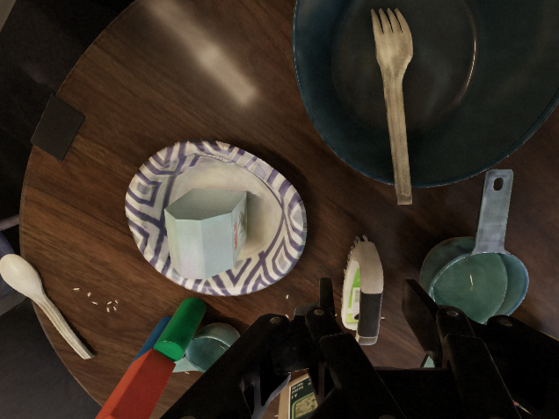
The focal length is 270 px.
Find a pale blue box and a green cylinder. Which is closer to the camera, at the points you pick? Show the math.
Pale blue box: at (214, 233), depth ≈ 20.2 cm
Green cylinder: at (177, 338), depth ≈ 25.8 cm
Compare the depths: 20.2 < 25.8
Closer to the camera: pale blue box
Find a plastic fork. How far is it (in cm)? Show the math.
Pixel: (395, 55)
Edges: (389, 8), (411, 203)
Size in the image = √((411 − 389)² + (203 − 8)²) = 196 px
Physical size ≈ 14.4 cm
Distance from the camera = focal length × physical size ÷ size in the image = 270 × 14.4 ÷ 196 = 19.8 cm
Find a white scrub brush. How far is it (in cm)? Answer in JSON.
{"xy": [365, 282], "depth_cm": 23.1}
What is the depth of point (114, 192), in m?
0.258
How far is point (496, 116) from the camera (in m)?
0.202
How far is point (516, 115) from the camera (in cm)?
19.1
